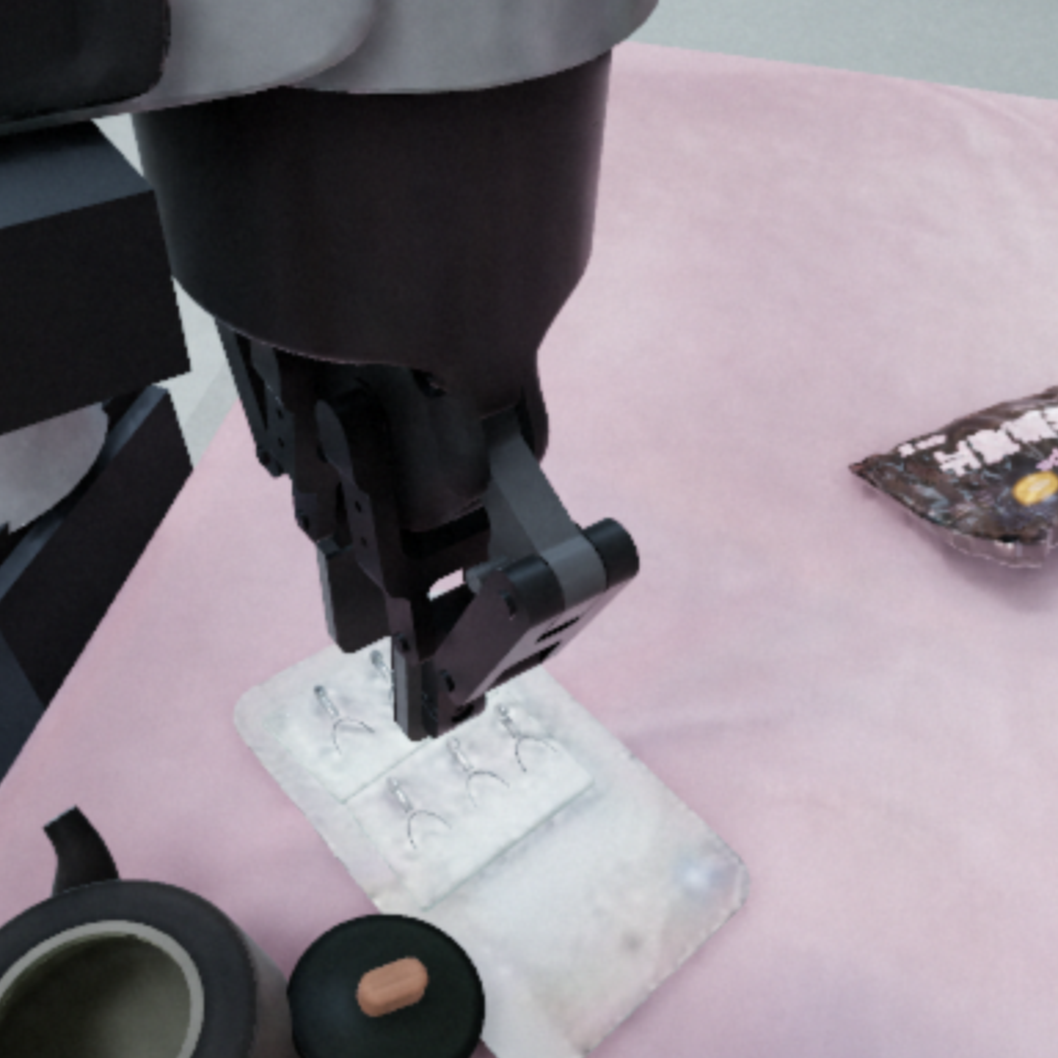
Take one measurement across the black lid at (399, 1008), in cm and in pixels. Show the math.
Physical span ~ 5.8 cm
Opposite edges: (289, 1008), (484, 1008)
Apparent span = 484 - 289 = 195 px
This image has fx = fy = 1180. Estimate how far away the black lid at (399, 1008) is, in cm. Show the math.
Distance = focal length * physical span / apparent span = 1180 * 5.8 / 195 = 35.1 cm
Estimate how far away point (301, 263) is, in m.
0.171
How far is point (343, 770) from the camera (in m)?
0.416
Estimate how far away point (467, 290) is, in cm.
18.0
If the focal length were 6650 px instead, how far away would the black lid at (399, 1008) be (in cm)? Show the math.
Distance = focal length * physical span / apparent span = 6650 * 5.8 / 195 = 197.8 cm
